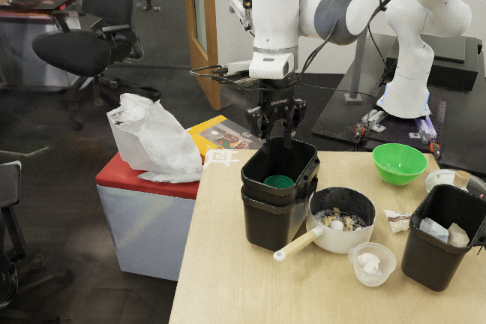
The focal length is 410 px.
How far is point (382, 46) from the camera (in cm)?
219.7
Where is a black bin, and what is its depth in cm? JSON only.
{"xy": [433, 252], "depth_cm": 82.3}
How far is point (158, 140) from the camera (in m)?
1.357
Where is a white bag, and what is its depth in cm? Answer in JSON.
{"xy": [145, 131], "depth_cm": 134.2}
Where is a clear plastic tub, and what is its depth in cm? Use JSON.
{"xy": [385, 260], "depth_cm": 91.5}
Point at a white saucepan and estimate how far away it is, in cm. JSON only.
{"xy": [345, 239], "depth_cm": 93.9}
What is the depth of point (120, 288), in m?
1.762
